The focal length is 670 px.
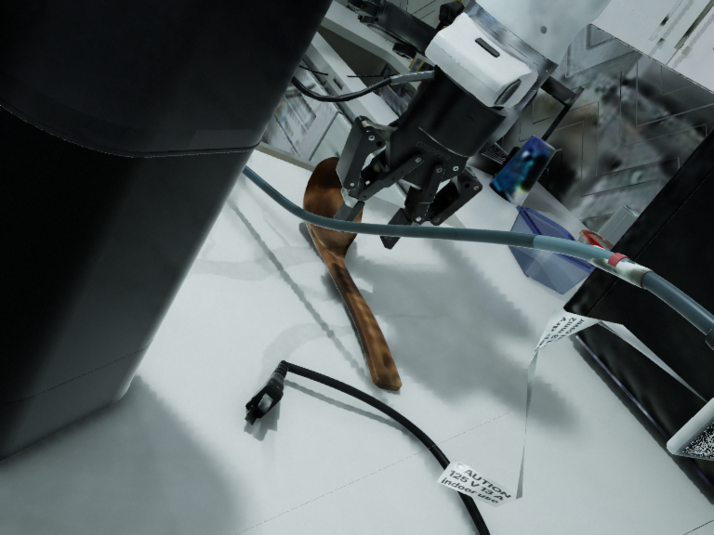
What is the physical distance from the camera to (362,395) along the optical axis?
0.493m

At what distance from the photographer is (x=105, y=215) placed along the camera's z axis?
252 mm

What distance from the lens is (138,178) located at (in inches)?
9.96

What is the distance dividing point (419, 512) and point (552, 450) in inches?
8.65

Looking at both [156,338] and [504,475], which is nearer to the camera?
[156,338]

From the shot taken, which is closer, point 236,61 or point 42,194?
point 42,194

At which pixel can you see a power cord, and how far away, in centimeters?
(263, 399), 41.9 centimeters

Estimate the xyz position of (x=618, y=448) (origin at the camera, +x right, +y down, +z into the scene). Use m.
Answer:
(0.272, 0.188, 0.701)

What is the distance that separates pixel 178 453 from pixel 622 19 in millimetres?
1274

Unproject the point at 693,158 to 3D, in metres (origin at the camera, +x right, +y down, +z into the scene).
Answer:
(0.398, -0.129, 0.798)

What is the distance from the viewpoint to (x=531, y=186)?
140.4cm

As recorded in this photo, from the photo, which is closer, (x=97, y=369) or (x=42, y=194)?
(x=42, y=194)

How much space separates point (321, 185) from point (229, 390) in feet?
1.094

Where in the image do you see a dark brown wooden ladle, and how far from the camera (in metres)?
[382, 376], 0.543 metres

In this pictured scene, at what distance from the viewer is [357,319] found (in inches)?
23.23

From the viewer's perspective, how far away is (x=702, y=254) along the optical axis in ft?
2.517

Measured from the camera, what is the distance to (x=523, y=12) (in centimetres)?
49.8

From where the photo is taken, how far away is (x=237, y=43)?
0.249m

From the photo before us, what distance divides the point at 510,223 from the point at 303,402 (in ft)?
2.850
